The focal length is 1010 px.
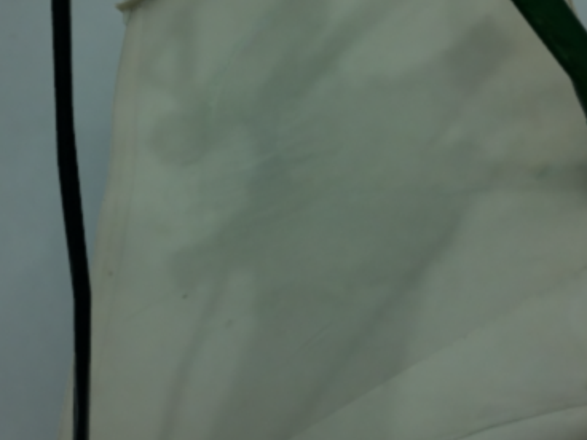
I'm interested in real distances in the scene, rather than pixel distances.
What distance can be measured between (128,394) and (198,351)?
0.031 metres

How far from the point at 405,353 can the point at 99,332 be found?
14.3cm

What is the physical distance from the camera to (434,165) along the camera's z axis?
395 mm

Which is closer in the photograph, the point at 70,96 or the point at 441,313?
the point at 70,96

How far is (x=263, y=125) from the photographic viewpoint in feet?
1.539

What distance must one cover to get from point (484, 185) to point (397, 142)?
54 millimetres

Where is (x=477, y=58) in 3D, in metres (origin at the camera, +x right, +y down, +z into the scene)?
(0.075, -0.066, 0.406)

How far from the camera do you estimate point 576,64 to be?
295mm

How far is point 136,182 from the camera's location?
1.561ft

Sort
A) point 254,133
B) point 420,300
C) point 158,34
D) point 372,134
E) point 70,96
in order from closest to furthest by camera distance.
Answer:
point 70,96 → point 420,300 → point 372,134 → point 254,133 → point 158,34

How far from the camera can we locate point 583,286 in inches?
12.64

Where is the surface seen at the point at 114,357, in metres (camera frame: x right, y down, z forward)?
(-0.071, 0.055, 0.413)

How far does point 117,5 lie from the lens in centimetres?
53.2

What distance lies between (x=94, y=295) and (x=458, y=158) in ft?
0.539

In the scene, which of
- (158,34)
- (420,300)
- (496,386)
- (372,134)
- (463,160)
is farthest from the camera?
(158,34)

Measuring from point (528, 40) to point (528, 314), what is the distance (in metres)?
0.123

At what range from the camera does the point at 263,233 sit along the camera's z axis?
43.4 centimetres

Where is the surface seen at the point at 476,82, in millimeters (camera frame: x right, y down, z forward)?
(73, -55, 402)

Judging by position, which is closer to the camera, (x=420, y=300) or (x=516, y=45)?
(x=420, y=300)

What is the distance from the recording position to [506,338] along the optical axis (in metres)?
0.327

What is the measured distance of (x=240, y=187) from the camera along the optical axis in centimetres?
46.1

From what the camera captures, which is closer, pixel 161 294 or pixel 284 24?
pixel 161 294

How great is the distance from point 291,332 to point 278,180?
0.294ft
